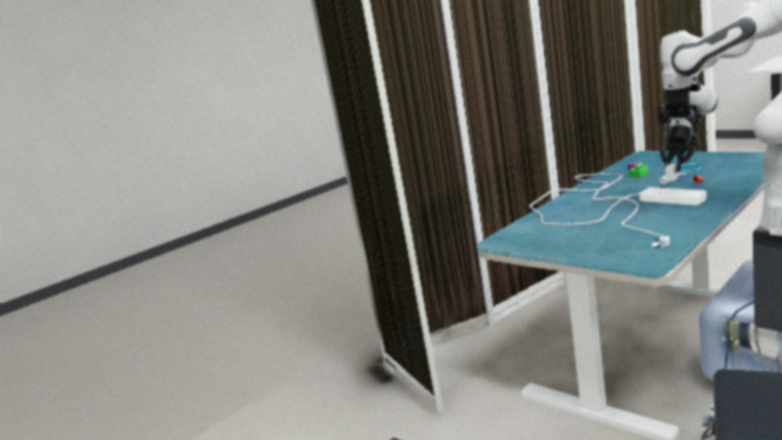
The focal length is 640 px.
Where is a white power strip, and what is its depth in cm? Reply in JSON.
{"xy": [665, 198], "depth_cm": 240.6}
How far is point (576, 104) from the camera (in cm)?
328.2
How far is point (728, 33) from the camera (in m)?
1.870
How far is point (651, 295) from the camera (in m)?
3.179
